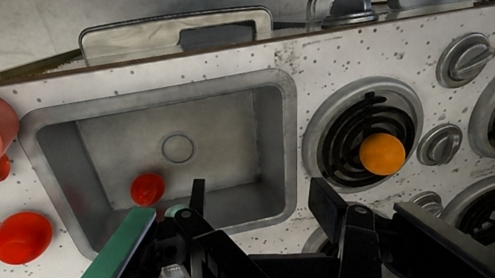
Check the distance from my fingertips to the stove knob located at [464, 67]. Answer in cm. 24.9cm
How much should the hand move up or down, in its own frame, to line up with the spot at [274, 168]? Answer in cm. down: 5.0cm
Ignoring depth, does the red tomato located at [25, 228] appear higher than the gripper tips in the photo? no
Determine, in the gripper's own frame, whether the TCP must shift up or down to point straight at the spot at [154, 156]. down
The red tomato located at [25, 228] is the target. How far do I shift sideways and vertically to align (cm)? left: 19.8cm and down: 7.0cm
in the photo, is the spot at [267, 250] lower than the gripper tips yes
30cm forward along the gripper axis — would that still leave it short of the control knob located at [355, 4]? no
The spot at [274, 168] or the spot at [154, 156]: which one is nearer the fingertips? the spot at [274, 168]
